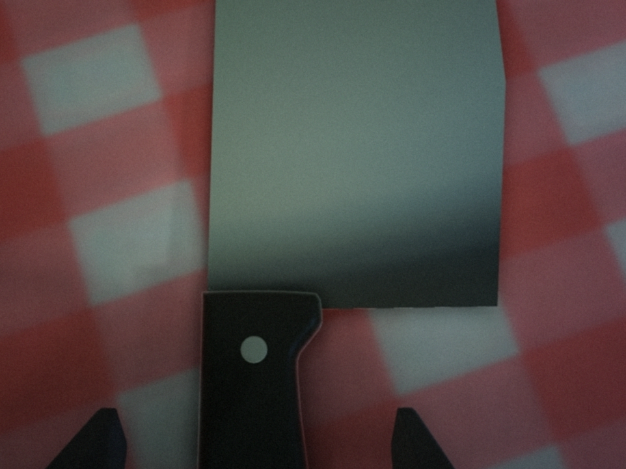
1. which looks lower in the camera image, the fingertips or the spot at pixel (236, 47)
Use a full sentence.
The fingertips are lower in the camera image.
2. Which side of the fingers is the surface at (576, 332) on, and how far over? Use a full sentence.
The sideways correction needed to align the end effector with the surface at (576, 332) is 3 inches right.
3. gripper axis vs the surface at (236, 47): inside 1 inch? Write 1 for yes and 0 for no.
0
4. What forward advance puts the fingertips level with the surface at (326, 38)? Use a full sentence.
Along where the gripper points, the separation between its tips and the surface at (326, 38) is 4 inches.
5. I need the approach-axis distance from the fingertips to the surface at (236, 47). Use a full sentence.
For the fingertips to be even with the surface at (236, 47), the arm must advance 4 inches.
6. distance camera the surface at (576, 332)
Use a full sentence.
In camera coordinates, the surface at (576, 332) has a depth of 6 inches.
